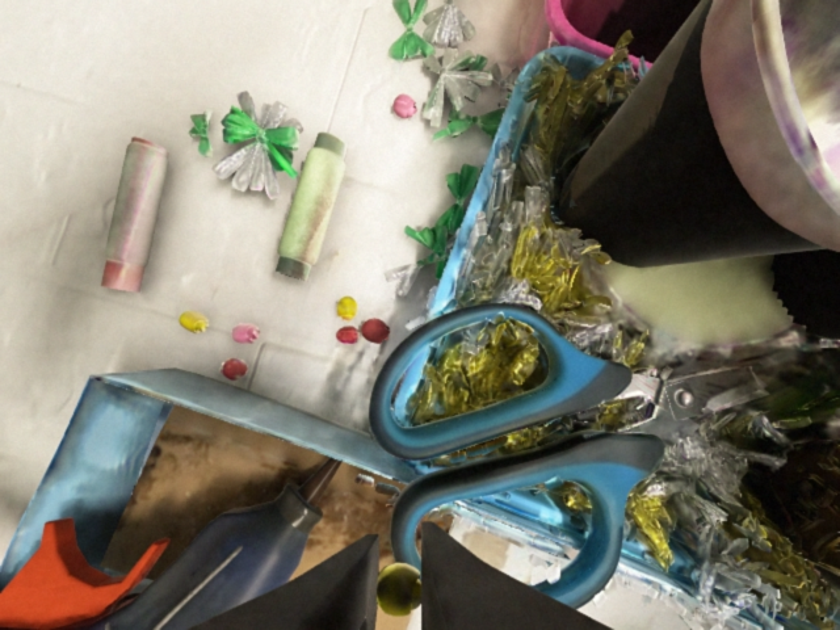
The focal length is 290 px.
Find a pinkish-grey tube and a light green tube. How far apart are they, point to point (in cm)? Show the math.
Pinkish-grey tube: at (133, 256), depth ≈ 11.9 cm
Light green tube: at (307, 211), depth ≈ 11.7 cm
Offset across the image ≈ 7.4 cm
Depth offset = 11.9 - 11.7 = 0.2 cm
Total distance = √(offset across the image² + depth offset²) = √(7.4² + 0.2²) = 7.4 cm
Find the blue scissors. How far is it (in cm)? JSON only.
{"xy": [588, 466], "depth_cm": 9.4}
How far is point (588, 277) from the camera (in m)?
0.110
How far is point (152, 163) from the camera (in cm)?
11.9
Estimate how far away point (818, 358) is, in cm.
10.9
